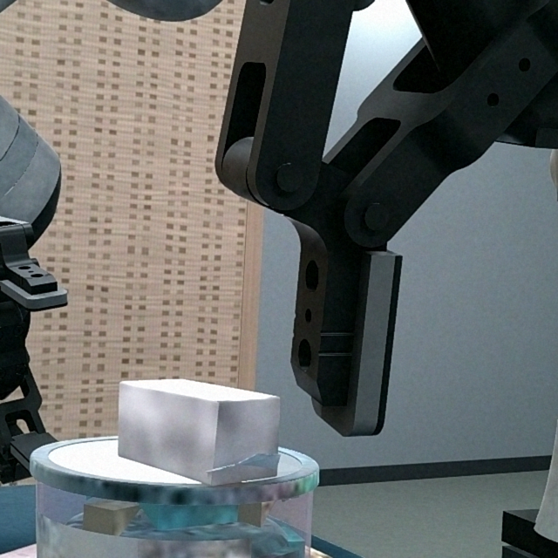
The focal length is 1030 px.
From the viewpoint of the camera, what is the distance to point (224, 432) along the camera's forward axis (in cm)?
33.9

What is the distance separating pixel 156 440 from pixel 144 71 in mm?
1280

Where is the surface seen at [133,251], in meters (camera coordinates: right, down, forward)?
(-0.222, -0.042, 1.575)

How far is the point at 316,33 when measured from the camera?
0.180 meters

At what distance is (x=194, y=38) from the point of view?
5.299ft

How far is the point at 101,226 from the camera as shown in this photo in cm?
154.9

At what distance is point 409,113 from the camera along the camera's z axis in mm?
196

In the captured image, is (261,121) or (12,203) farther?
(12,203)

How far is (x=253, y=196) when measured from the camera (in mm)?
187

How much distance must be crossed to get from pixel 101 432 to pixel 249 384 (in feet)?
0.847

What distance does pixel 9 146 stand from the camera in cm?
70.5

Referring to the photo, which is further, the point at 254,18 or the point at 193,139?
the point at 193,139

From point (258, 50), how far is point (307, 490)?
0.211 metres

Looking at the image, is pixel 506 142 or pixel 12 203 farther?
pixel 12 203

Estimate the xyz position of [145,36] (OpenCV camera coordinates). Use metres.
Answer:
(-0.205, -0.372, 1.575)

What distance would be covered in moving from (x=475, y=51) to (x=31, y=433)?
437 mm

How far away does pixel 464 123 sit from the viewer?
7.40 inches

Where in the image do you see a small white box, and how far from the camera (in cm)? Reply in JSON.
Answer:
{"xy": [223, 436], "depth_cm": 33.9}
